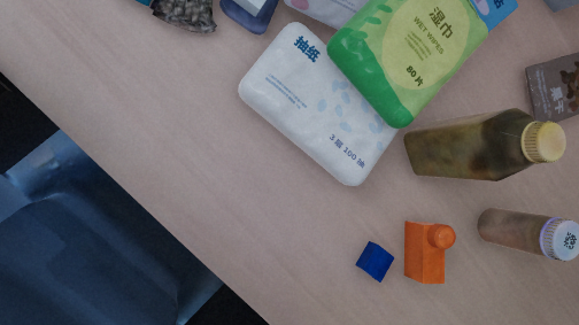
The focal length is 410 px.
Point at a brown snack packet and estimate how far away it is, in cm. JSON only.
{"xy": [564, 82], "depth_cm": 53.8}
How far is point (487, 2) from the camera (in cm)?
45.9
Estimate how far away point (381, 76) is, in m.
0.37
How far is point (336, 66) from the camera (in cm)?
39.4
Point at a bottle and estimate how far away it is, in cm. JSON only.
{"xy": [464, 149], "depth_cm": 37.7}
